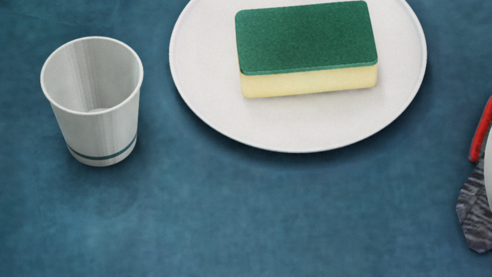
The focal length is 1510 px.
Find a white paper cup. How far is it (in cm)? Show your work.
Position in the image: (102, 90)
Edge pixels: (75, 39), (127, 155)
Apparent size = √((127 − 75)² + (155 − 39)²) = 127 px
Real size ≈ 9.6 cm
Depth = focal length × real size / apparent size = 1510 × 9.6 / 127 = 114.1 cm
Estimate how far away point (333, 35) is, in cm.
116.5
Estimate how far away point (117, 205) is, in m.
1.12
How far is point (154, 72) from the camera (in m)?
1.19
